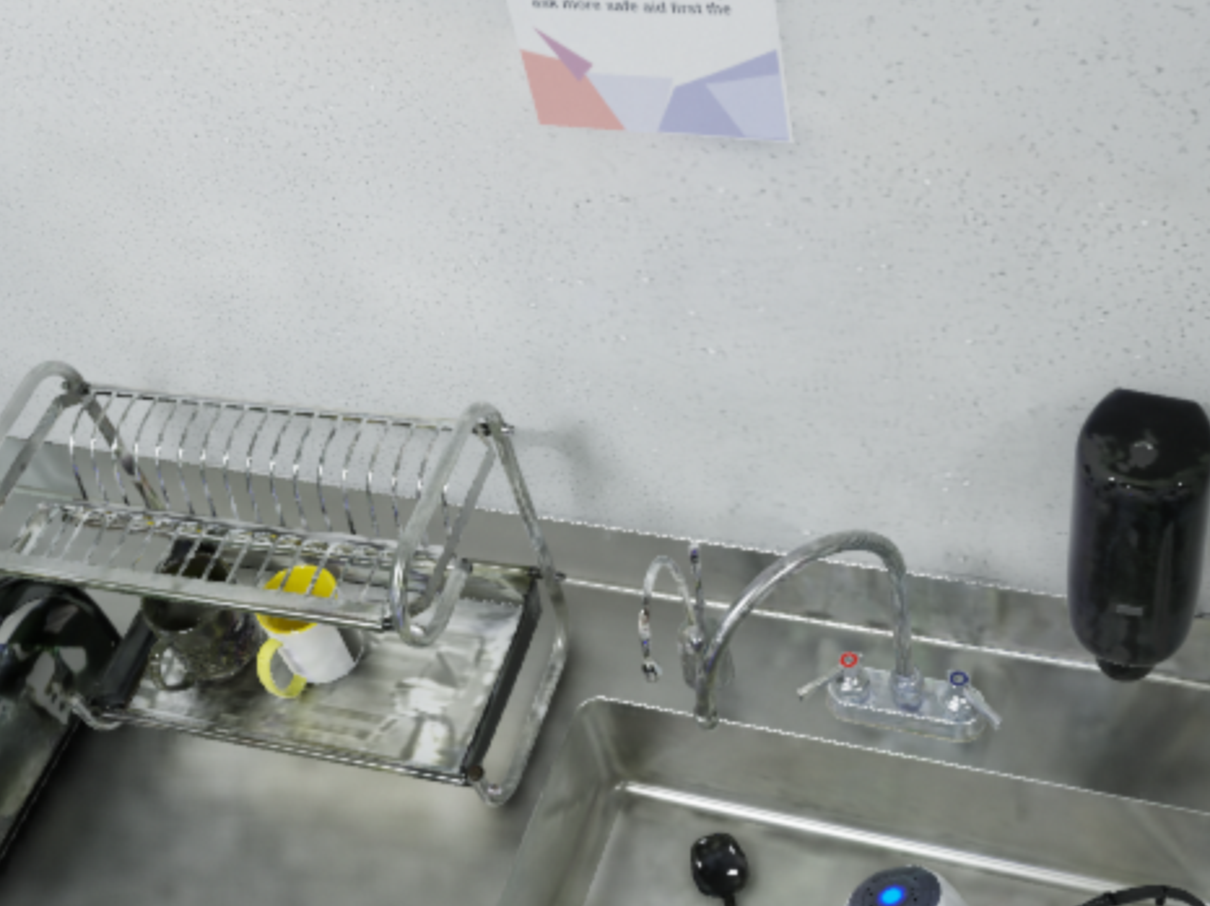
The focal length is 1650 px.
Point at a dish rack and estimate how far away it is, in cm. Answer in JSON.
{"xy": [401, 702], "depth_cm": 164.5}
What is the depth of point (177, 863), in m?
1.66
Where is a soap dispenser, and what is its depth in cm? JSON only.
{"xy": [1128, 528], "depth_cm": 123.4}
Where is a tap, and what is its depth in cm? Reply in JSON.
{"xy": [925, 717], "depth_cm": 154.3}
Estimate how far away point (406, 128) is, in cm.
131.3
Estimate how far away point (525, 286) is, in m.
1.42
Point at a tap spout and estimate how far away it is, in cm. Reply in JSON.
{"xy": [904, 658], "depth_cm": 151.0}
